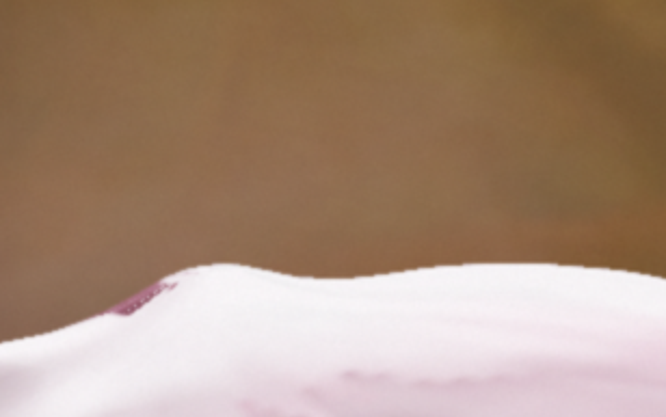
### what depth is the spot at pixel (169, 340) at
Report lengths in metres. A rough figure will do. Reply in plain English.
Around 0.07 m.

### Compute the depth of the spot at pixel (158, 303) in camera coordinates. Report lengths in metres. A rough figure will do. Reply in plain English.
About 0.07 m.

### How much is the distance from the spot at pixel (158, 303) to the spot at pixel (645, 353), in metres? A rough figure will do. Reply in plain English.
roughly 0.02 m

